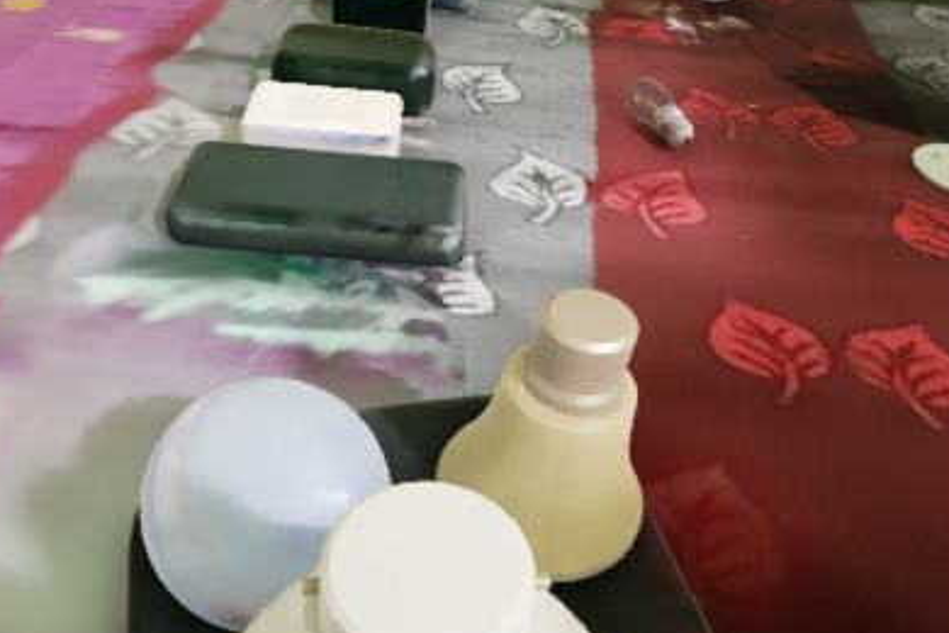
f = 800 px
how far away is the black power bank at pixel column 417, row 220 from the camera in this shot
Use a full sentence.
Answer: The black power bank at pixel column 417, row 220 lies at roughly 0.335 metres from the camera.
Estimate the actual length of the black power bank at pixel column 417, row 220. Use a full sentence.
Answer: In the real world, the longest dimension of the black power bank at pixel column 417, row 220 is about 0.125 metres.
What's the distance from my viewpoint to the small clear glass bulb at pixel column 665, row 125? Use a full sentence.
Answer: The small clear glass bulb at pixel column 665, row 125 appears at a camera distance of 0.428 metres.
